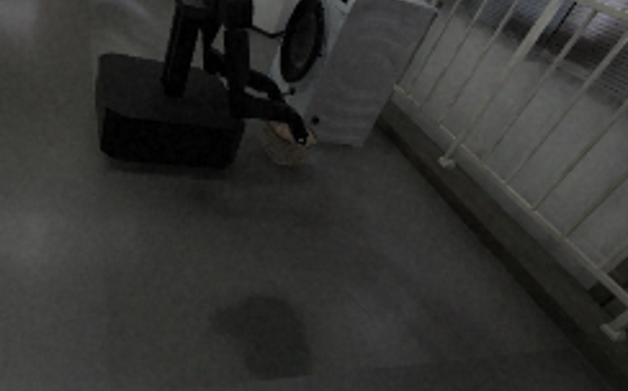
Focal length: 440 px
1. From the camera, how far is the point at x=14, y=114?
175 centimeters.
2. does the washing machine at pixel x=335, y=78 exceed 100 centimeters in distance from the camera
Yep.
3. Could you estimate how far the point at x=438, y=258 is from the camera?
219 centimeters.
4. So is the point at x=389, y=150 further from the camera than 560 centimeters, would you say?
Nope.
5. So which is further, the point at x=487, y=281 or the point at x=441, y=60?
The point at x=441, y=60.
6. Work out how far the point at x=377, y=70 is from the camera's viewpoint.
250 centimeters.
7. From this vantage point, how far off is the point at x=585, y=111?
252 centimeters.
